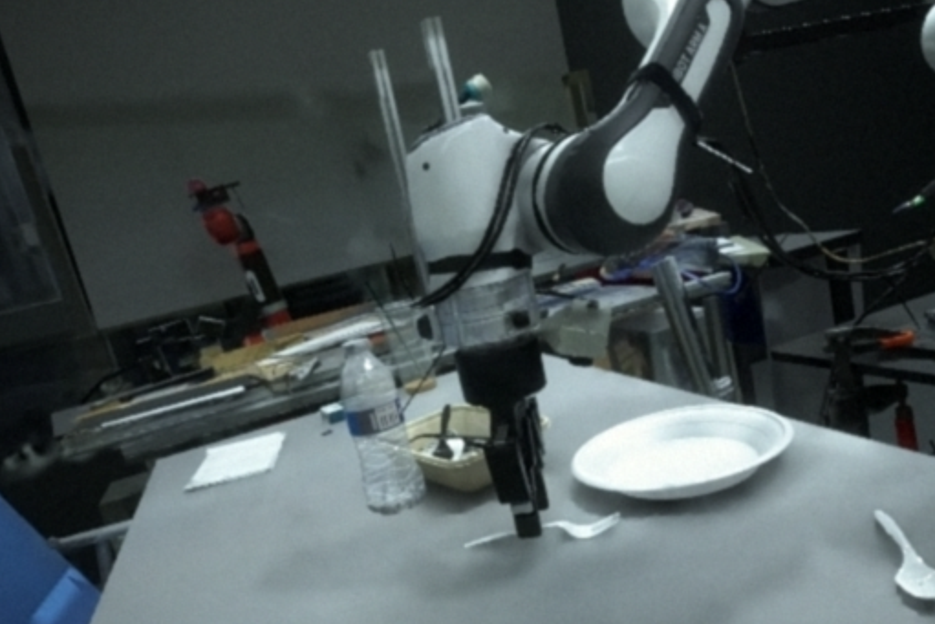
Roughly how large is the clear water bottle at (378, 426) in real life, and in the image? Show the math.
Real size ≈ 17.9 cm
Opposite edges: (360, 353), (400, 512)
Size in pixels = √((400 - 360)² + (512 - 353)²) = 164 px
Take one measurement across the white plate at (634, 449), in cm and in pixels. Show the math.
Real size ≈ 21.8 cm
Opposite edges: (573, 474), (793, 430)
Size in pixels = √((793 - 573)² + (474 - 430)²) = 224 px
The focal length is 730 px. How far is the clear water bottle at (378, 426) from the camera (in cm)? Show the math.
Distance from the camera = focal length × real size / size in pixels = 730 × 17.9 / 164 = 79.7 cm
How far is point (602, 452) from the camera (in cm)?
81.3
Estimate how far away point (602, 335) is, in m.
0.558
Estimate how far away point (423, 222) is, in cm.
58.6
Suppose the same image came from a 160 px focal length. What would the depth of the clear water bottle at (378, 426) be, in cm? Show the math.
Distance from the camera = focal length × real size / size in pixels = 160 × 17.9 / 164 = 17.5 cm
